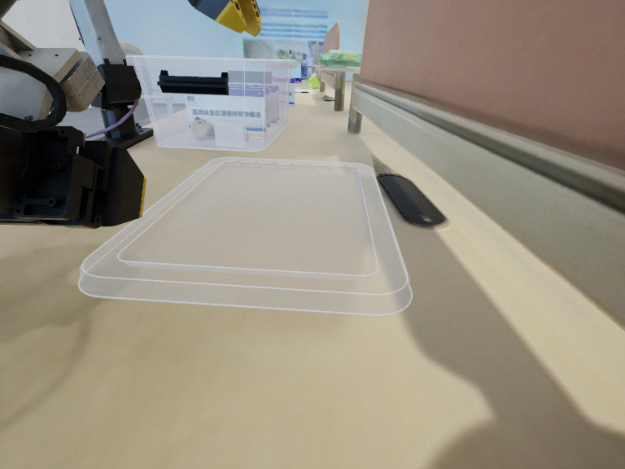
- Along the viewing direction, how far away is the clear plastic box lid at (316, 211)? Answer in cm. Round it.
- roughly 42 centimeters
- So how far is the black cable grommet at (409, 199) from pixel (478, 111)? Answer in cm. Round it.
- roughly 20 centimeters
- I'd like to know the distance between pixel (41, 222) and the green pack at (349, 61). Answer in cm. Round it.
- roughly 119 centimeters
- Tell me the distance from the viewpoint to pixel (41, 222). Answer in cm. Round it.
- roughly 21 centimeters
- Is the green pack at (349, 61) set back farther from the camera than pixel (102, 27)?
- yes
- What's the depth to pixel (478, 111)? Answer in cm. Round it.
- roughly 29 centimeters
